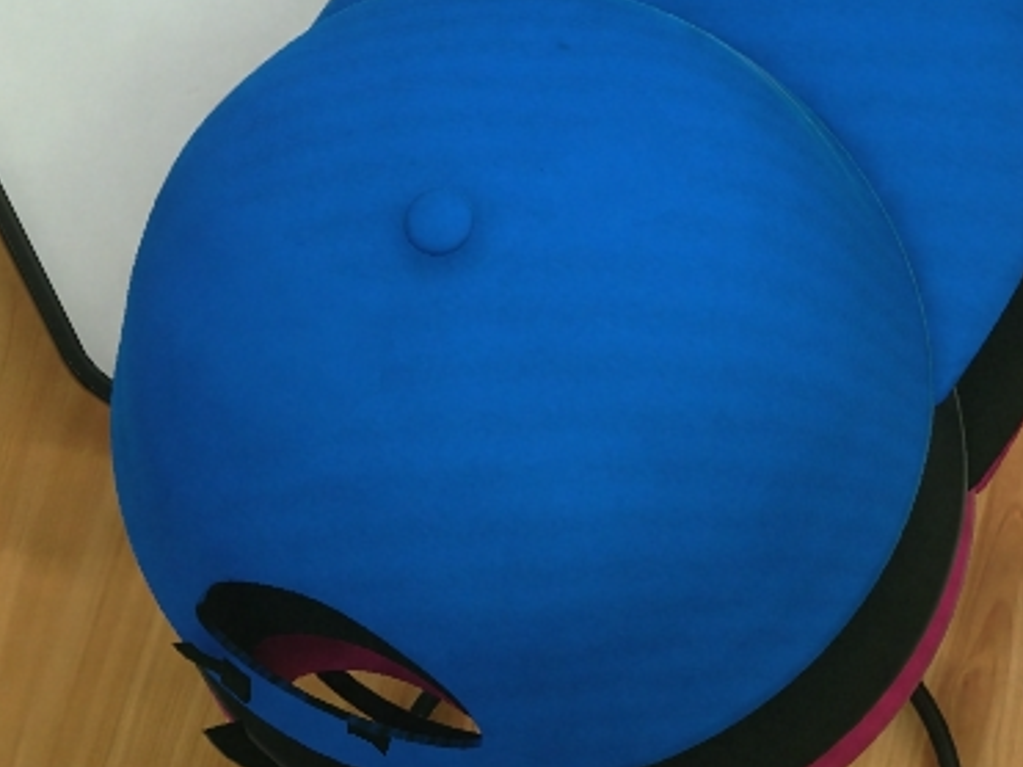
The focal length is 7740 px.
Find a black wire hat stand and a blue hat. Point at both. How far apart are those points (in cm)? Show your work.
Black wire hat stand: at (936, 724), depth: about 189.4 cm
Blue hat: at (530, 172), depth: about 161.5 cm
Gap across the image: about 17.1 cm
Depth gap = 189.4 - 161.5 = 27.9 cm
Total distance = sqrt(gap across the image^2 + depth gap^2) = sqrt(17.1^2 + 27.9^2) = 32.7 cm
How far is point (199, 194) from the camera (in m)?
1.652
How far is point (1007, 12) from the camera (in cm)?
171.9
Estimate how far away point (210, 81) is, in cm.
193.3
